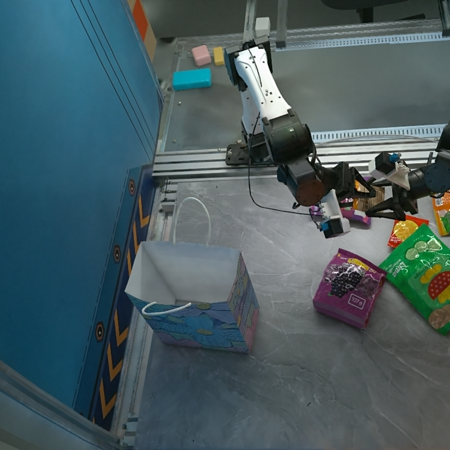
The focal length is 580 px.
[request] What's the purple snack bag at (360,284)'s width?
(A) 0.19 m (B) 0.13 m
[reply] (B)
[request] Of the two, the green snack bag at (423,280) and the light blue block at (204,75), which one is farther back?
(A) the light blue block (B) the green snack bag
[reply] (A)
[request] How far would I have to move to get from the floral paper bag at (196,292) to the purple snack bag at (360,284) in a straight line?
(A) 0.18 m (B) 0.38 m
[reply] (B)
